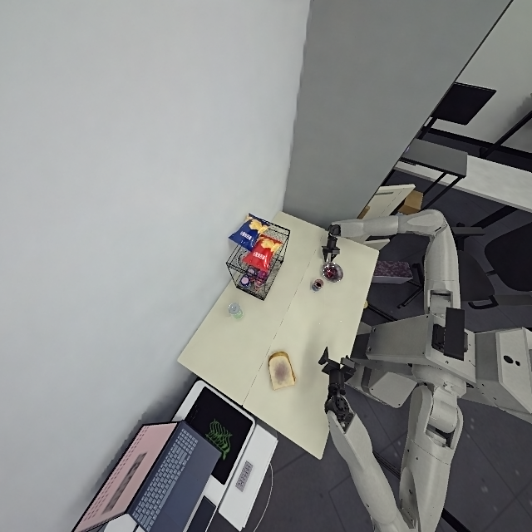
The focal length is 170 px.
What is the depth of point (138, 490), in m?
0.78
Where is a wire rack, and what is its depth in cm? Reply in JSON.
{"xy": [253, 294], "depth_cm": 105.7}
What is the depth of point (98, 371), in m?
0.49
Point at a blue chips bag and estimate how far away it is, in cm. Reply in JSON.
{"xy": [248, 229], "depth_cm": 81.4}
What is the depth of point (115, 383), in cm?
57.9
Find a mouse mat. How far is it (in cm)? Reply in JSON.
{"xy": [226, 428], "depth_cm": 90.9}
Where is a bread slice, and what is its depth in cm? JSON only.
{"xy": [279, 373], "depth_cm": 84.3}
